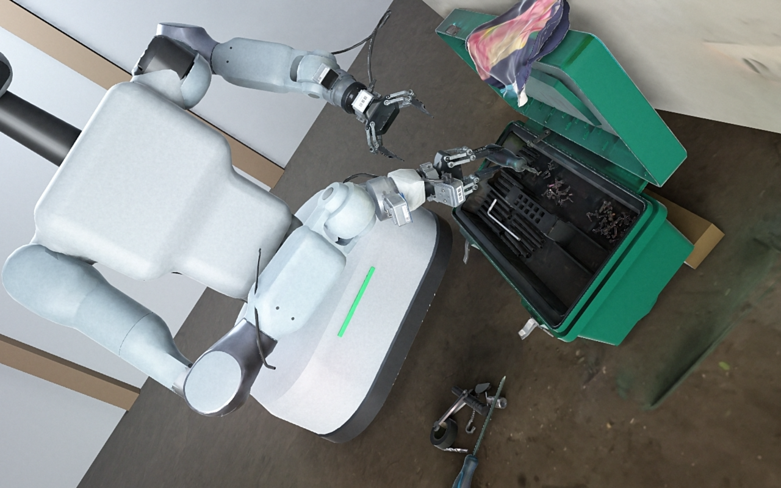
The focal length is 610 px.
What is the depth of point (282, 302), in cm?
97.6
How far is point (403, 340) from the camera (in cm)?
130.1
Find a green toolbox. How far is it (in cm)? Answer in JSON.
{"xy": [611, 106], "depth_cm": 71.5}
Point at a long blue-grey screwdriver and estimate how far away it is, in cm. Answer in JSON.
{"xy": [459, 482], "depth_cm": 103.7}
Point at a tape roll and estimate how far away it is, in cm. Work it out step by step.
Pixel: (443, 444)
Edges: (436, 446), (452, 419)
Size in pixels = √((452 - 436)² + (446 - 419)²) = 31 px
Real size ≈ 5.7 cm
Distance from the camera = focal length · real size / size in pixels = 610 · 5.7 / 31 = 112.2 cm
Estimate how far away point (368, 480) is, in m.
1.295
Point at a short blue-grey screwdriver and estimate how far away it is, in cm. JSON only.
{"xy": [507, 158], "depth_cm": 106.7}
